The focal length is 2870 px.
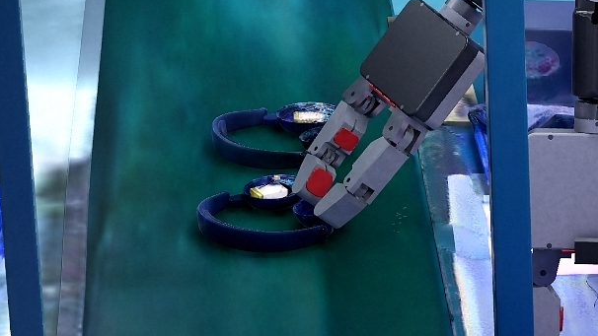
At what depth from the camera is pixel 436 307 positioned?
320.6cm

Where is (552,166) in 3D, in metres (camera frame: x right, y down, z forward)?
(0.242, -0.002, 2.752)

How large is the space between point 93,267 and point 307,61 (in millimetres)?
711

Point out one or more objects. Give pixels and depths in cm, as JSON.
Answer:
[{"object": "dark blue headphones", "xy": [216, 232], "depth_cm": 336.6}]

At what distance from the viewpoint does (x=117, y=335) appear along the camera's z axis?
3164mm

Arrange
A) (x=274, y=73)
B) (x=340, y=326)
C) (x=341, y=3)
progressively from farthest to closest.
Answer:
1. (x=341, y=3)
2. (x=274, y=73)
3. (x=340, y=326)

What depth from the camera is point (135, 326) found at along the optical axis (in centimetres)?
318.3

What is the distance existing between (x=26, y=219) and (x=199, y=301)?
0.703 metres

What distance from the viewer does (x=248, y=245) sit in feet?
10.979

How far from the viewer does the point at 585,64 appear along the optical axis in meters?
2.733

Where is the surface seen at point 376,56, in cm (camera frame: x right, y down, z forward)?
(9.1, -13.0, 335.8)

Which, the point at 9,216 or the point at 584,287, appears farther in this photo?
the point at 584,287

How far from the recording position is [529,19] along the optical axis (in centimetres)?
368.6

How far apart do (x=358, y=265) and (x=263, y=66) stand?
0.674 meters

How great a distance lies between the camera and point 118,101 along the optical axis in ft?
12.539

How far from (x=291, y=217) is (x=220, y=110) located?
0.369 meters

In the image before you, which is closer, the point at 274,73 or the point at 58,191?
the point at 58,191

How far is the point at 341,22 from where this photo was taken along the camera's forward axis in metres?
4.088
